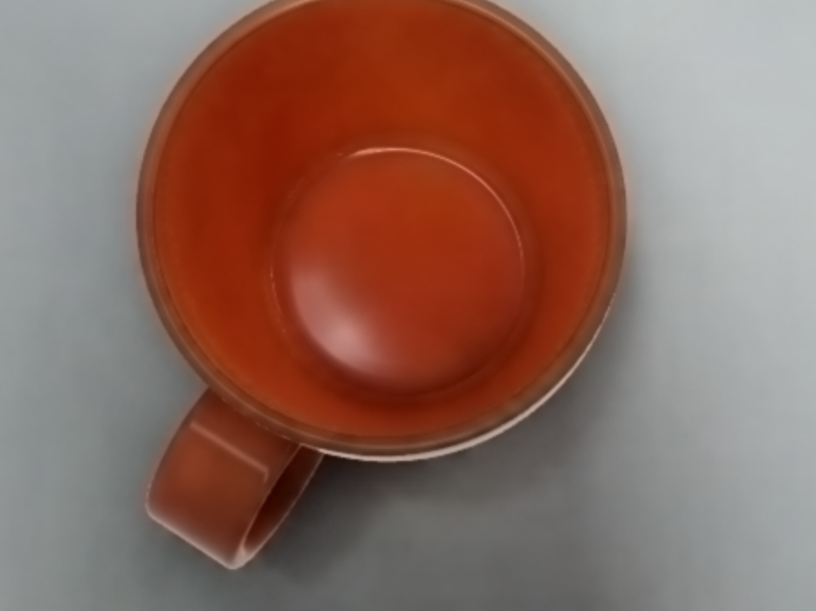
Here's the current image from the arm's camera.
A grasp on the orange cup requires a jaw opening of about 5.8 cm.
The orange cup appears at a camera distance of 18.8 cm.
